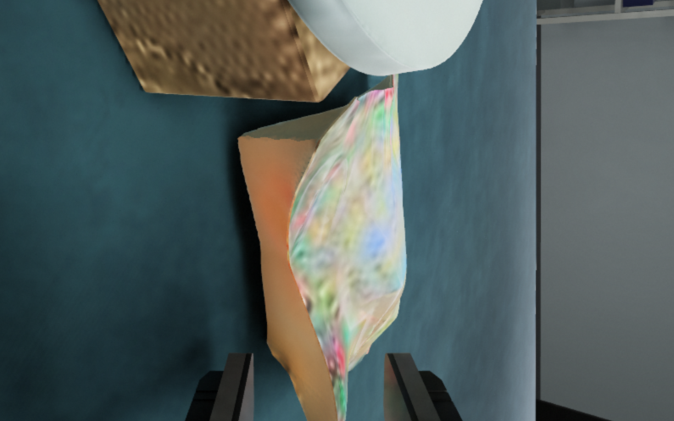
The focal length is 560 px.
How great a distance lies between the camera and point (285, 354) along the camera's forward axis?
0.198 m

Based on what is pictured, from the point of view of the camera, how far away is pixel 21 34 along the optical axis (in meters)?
0.115

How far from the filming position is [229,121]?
0.575 ft

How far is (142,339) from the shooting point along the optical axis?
15.6 cm

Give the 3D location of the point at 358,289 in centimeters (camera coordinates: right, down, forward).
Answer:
(0.7, 2.6, 19.1)

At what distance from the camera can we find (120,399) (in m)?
0.153

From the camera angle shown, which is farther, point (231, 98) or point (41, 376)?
point (231, 98)

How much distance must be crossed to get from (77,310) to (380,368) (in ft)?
0.611

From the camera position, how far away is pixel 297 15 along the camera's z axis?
4.01 inches

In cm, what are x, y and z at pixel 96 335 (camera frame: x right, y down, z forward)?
(-6.1, 3.2, 14.3)

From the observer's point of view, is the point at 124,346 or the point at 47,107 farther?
the point at 124,346

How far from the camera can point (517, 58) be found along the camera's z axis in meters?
0.457

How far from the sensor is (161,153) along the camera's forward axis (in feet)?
0.503

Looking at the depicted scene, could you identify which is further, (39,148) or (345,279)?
(345,279)

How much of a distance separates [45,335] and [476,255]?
0.329 m

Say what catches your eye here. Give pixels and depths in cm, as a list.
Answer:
- small plastic packet (313,245): 17.5 cm

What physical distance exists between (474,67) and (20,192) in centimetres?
30.9

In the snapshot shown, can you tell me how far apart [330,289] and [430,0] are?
94mm
